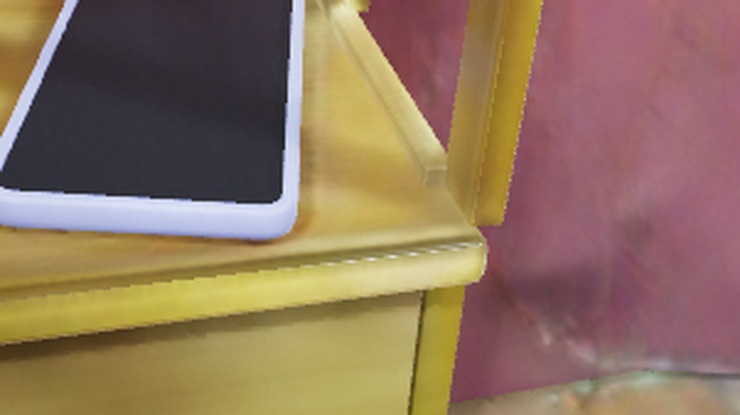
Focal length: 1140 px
In the depth comparison of the surface at (291, 212) and the smartphone at (197, 87), the closer one is the surface at (291, 212).
The surface at (394, 20) appears at a camera distance of 0.622 metres.
In this image, the surface at (699, 399) is behind the surface at (183, 163) by roughly 0.510 metres.
The z-distance from the camera to the surface at (497, 318) is 0.774 metres.
In this image, the depth of the surface at (667, 158) is roughly 0.720 metres.
The straight-line distance between the smartphone at (197, 87) and the surface at (497, 318) is 0.434 metres.
The camera is separated from the surface at (111, 394) by 0.335 metres.
Going straight from the surface at (699, 399) to the surface at (394, 20) covers 0.414 metres.
